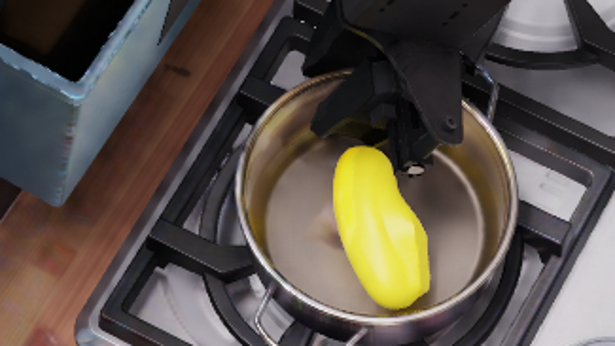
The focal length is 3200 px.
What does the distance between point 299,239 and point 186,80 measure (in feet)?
0.310

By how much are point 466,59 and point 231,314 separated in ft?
0.389

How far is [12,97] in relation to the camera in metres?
1.008

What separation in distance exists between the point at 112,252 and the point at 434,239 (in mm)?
117

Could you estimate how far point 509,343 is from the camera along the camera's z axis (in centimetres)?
108.8

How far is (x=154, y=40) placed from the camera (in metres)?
1.058

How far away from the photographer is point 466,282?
1085mm

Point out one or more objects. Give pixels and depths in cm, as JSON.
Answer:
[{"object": "yellow banana", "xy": [390, 261], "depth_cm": 106.8}]

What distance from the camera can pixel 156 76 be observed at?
1155 millimetres

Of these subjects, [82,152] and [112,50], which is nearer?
[112,50]

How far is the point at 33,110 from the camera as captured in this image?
39.68 inches

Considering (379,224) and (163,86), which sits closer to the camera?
(379,224)

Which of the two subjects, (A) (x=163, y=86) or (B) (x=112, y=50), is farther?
(A) (x=163, y=86)

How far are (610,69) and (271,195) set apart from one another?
133mm

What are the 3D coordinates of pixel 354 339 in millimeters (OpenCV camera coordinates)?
(16, 55, 1048)

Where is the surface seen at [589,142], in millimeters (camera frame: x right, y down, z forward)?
(99, -11, 1122)

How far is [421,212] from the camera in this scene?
1.096m

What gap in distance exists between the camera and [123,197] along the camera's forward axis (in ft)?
3.720
